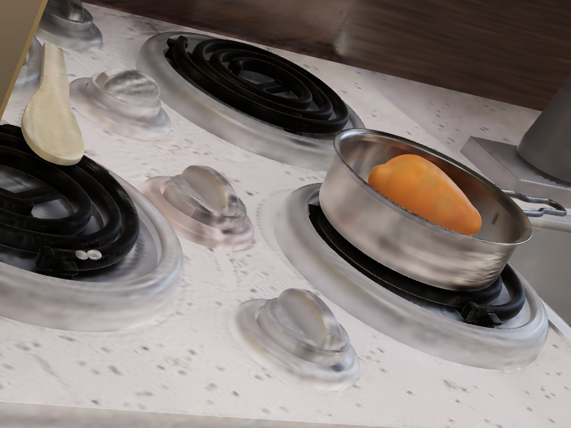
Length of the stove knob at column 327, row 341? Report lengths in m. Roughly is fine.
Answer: 0.04 m
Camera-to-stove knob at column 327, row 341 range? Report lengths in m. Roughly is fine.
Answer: 0.54 m
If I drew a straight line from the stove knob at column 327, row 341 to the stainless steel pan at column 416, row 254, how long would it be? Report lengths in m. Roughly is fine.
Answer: 0.08 m
